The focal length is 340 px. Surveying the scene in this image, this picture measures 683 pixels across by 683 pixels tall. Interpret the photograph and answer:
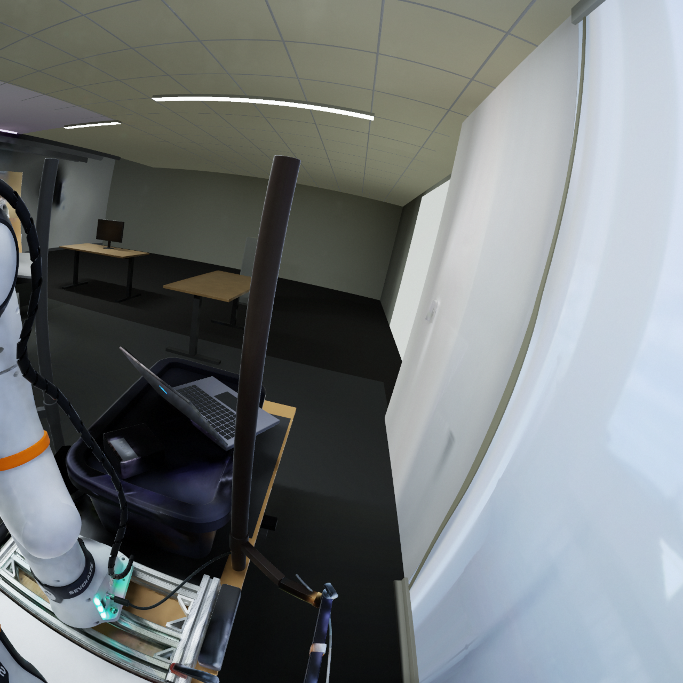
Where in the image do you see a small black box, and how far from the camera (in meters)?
(121,450), 0.606 meters

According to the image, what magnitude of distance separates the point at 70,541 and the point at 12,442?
138 millimetres

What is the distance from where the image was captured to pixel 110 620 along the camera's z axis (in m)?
0.389

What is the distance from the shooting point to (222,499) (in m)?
0.631

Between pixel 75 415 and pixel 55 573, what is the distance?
30.1 cm

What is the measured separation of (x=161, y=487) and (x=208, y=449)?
0.611 ft

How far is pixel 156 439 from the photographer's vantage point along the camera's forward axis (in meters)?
0.684

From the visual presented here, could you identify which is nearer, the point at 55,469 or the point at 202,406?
the point at 55,469

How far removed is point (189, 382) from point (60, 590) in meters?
0.755

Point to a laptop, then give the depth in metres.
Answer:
[212, 396], 0.995 metres

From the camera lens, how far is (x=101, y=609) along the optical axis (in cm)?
37.8

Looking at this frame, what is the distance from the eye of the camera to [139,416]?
80.0cm

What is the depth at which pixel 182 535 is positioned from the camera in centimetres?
60.7

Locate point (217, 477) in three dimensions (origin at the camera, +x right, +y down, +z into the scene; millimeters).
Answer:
(-282, 311, 711)

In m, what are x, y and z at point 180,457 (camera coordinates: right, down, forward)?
(-0.382, 0.274, 0.727)

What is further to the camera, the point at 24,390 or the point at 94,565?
the point at 94,565

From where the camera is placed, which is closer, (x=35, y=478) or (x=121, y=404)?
(x=35, y=478)

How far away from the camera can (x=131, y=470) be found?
1.972 ft

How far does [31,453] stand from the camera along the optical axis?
0.884 feet
